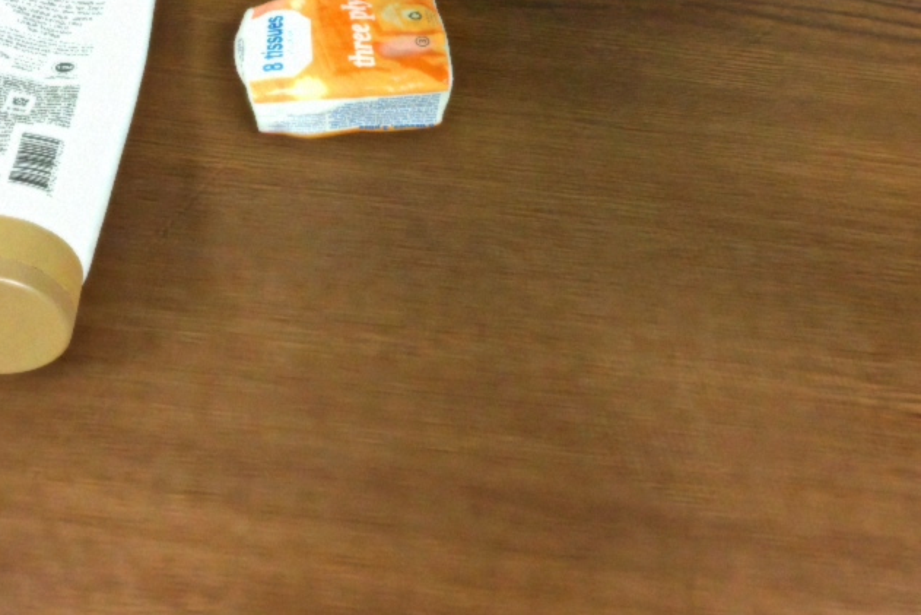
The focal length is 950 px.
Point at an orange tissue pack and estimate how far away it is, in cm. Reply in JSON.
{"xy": [394, 76], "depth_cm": 33.5}
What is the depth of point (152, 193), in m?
0.33
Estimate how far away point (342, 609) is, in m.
0.26
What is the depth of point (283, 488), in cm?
27.4
